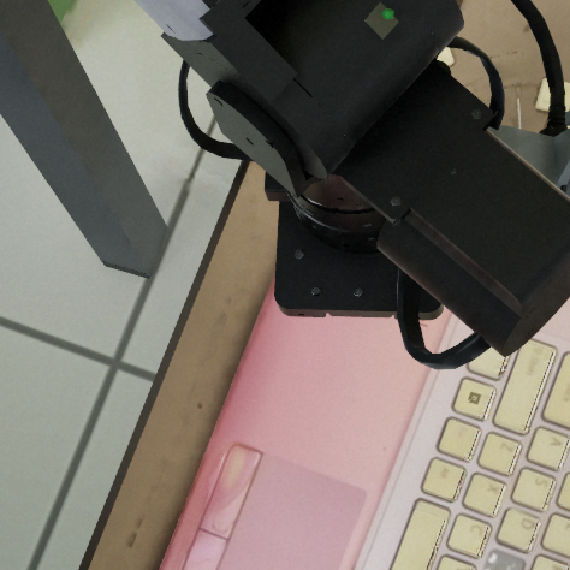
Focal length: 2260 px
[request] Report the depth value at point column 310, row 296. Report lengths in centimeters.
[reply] 86.9
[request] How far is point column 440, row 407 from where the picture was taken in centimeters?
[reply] 99.6
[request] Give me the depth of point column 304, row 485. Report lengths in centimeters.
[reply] 99.5
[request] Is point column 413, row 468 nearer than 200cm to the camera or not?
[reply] Yep
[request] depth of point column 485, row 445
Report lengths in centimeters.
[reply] 98.7
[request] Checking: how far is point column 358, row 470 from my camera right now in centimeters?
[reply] 99.4
